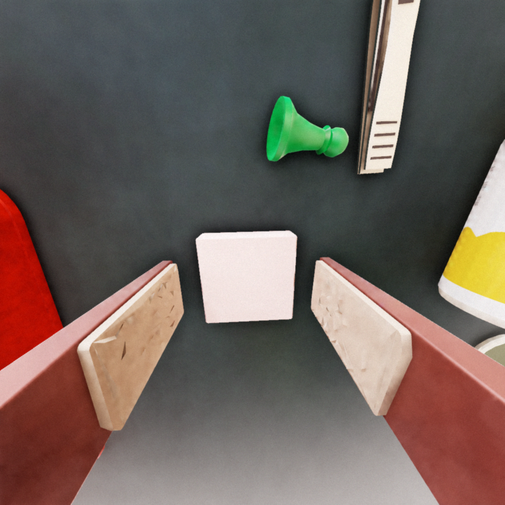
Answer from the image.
To aim the arm at the surface at (132, 2), jog it 3.4 centimetres to the left and 9.0 centimetres up.
To aim the arm at the surface at (277, 430), jog it 2.0 centimetres to the right and 11.6 centimetres down.
To aim the arm at the surface at (157, 393), jog it 5.4 centimetres to the left and 7.5 centimetres down.
From the look of it, the surface at (132, 2) is 5.2 centimetres from the camera.
Along the gripper's pointing direction, the surface at (157, 393) lies ahead of the fingertips by 1.2 centimetres.
